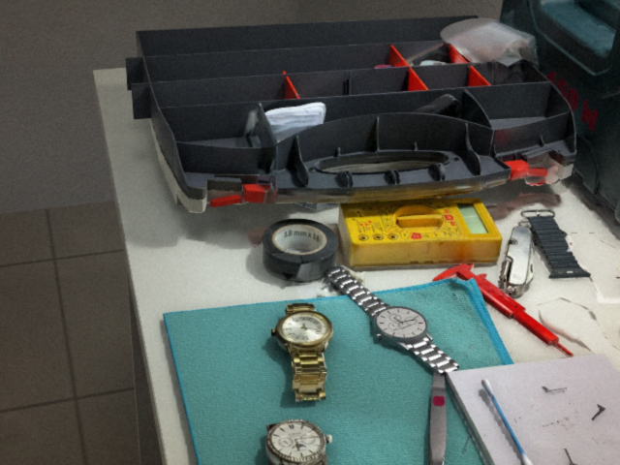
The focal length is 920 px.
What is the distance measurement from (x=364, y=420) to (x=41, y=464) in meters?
1.074

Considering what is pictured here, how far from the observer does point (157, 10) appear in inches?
78.79

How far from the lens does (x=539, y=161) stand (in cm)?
81.2

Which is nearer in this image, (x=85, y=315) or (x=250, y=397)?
(x=250, y=397)

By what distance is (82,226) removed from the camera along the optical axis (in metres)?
2.119

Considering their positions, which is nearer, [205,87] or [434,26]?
[205,87]

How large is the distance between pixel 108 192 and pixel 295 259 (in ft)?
5.157

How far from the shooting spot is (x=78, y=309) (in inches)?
73.23

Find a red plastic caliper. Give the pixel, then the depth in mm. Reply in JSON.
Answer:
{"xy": [529, 324], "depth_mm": 683}

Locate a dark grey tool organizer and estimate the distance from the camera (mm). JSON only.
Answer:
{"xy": [231, 91], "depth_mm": 842}

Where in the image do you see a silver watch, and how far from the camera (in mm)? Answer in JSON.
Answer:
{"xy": [394, 321], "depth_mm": 663}

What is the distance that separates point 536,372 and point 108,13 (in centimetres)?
157.4

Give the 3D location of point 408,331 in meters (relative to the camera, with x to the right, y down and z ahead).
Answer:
(0.070, 0.070, 0.653)

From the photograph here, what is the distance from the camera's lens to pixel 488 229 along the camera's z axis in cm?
75.3

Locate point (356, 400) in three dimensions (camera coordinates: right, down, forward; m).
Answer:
(0.030, 0.110, 0.603)

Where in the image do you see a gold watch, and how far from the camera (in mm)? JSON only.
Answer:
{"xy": [307, 361], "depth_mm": 619}

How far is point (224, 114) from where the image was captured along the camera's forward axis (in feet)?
2.610

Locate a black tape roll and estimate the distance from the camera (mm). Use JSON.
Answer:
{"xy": [284, 263], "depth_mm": 711}

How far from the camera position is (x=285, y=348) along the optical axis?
0.631 m

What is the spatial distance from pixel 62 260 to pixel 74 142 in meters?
0.287

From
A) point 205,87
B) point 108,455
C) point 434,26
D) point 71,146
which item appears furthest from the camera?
point 71,146

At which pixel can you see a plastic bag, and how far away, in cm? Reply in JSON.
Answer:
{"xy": [482, 35], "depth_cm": 91.9}

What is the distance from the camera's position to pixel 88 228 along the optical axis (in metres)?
2.113
